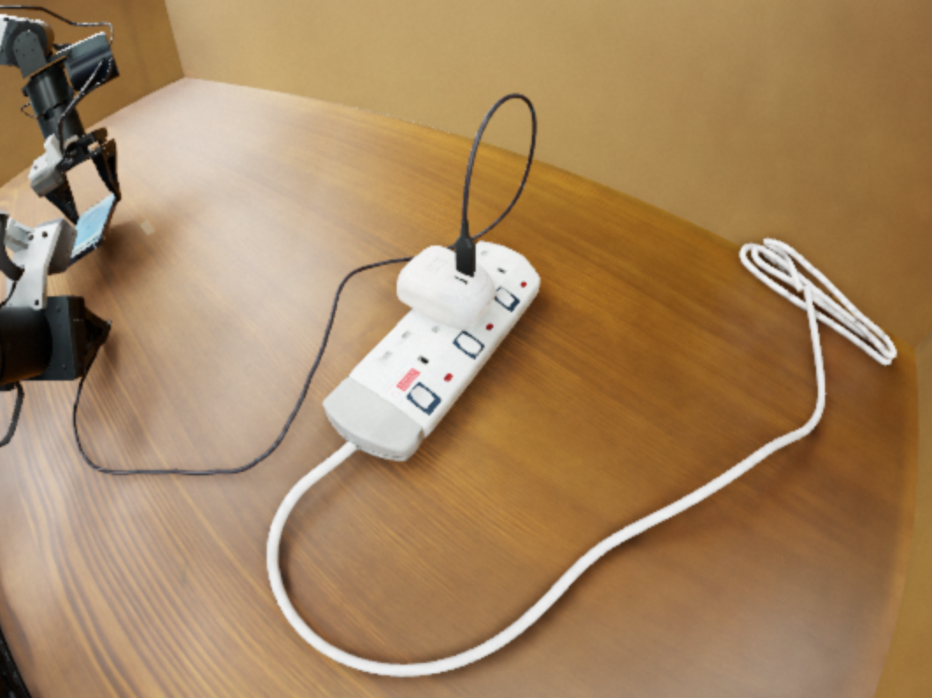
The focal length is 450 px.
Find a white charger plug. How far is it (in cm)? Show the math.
Location: (436, 270)
Edges: (405, 266), (489, 308)
Size in pixels = sqrt((489 - 405)**2 + (308 - 266)**2) = 94 px
True size ~ 6.8 cm
Depth = focal length * true size / size in pixels = 450 * 6.8 / 94 = 32.6 cm
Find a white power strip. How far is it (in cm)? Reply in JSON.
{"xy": [379, 411], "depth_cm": 28.1}
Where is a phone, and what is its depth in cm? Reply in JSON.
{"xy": [99, 223], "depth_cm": 42.0}
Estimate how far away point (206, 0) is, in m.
0.725
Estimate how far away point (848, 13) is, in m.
0.212
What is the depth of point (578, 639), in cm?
20.2
